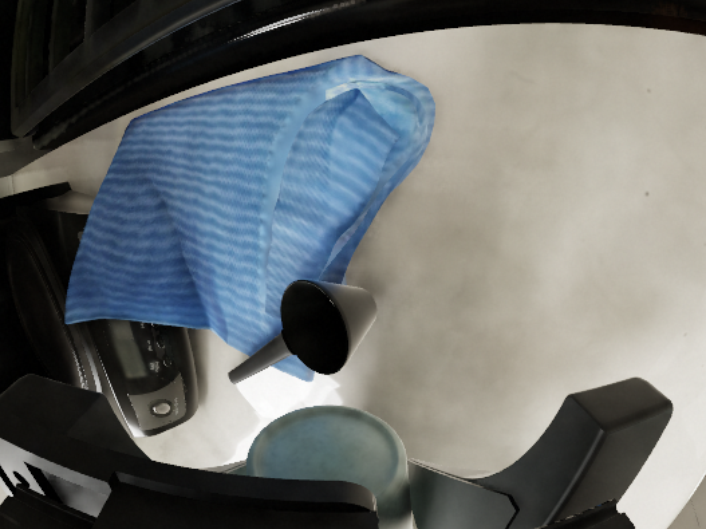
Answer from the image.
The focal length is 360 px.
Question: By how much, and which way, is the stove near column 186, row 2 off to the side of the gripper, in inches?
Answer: 2.0 inches left.

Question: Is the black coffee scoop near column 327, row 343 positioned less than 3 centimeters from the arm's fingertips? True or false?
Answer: False.

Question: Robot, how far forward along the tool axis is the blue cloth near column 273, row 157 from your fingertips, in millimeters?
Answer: 42 millimeters.

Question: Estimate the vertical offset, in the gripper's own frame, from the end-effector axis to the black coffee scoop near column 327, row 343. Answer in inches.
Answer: 2.3 inches up.

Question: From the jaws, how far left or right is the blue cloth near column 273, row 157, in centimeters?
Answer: 2.1 centimeters left.

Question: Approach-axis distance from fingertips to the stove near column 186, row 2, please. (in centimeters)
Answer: 1.4 centimeters.

